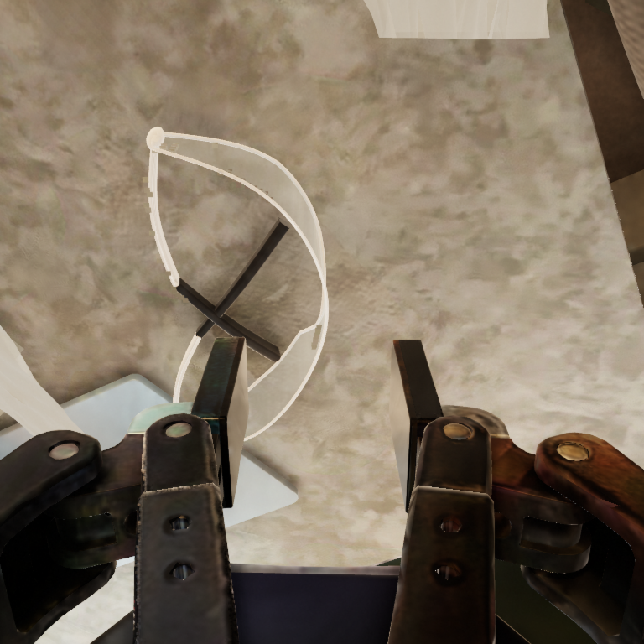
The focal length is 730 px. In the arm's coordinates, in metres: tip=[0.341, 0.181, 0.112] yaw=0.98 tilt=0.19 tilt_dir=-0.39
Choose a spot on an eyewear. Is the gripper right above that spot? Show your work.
Eyewear: pixel (238, 158)
Going straight down, the gripper lands at: (306, 158)
Error right in the image: about -0.025 m
Error up in the image: about 0.009 m
Image right, in the arm's axes = (cos(yaw), sin(yaw)) = (cos(0.98), sin(0.98)) = (0.557, 0.830)
Image up, in the arm's axes = (-sin(yaw), cos(yaw)) = (-0.830, 0.557)
Move = error right * image right + error up * image up = -0.025 * (0.557, 0.830) + 0.009 * (-0.830, 0.557) = (-0.021, -0.016) m
Goal = tip + move = (0.341, 0.181) + (-0.021, -0.016) = (0.320, 0.165) m
Distance to move = sqrt((-0.021)^2 + (-0.016)^2) = 0.026 m
Lined up (within 0.02 m)? 0.026 >= 0.02, so no
